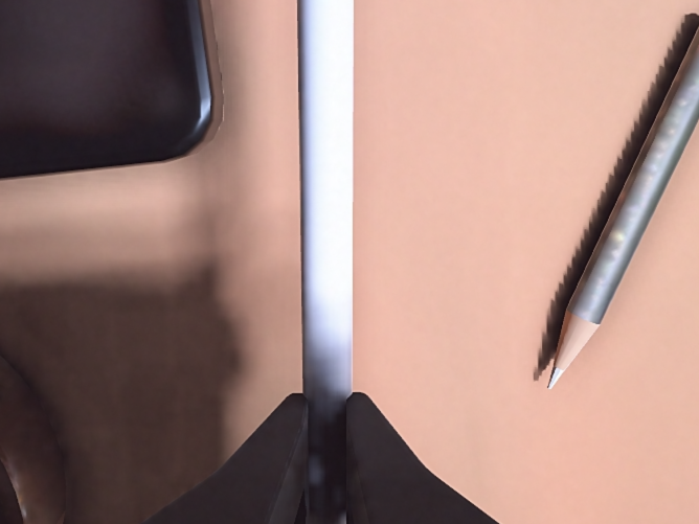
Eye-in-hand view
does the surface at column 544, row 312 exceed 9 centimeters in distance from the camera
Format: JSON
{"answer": true}
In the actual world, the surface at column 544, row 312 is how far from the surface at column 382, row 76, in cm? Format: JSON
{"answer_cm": 6.0}
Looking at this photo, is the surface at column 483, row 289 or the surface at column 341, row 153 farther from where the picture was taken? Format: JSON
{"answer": "surface at column 483, row 289"}
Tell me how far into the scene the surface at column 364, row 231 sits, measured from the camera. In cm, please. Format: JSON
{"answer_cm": 14.7}
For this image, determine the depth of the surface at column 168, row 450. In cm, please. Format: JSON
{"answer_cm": 15.7}
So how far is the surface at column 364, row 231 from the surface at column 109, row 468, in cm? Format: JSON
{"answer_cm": 7.8}
